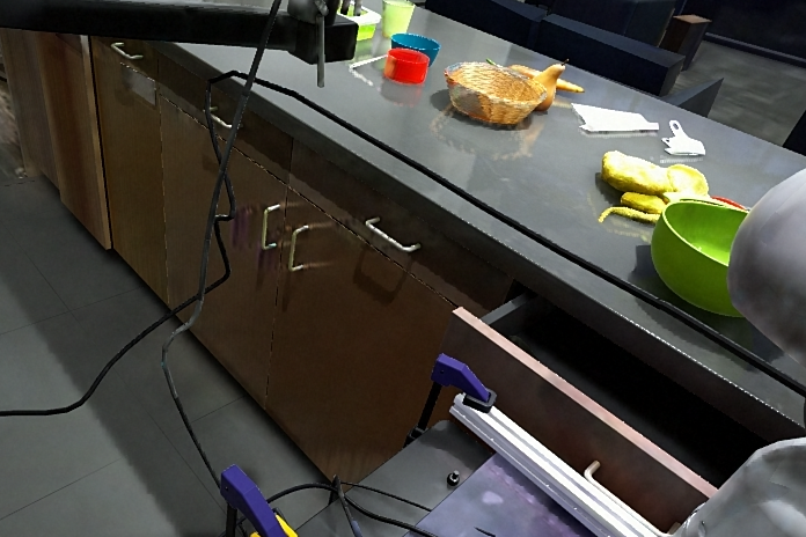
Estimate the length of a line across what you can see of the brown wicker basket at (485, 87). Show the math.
Actual size ≈ 18.6 cm
Edge pixels: (445, 81), (538, 104)
Size in the image = √((538 - 445)² + (104 - 81)²) = 96 px
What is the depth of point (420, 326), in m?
1.02
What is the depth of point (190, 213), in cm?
153.2
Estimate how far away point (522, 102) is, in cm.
112.2
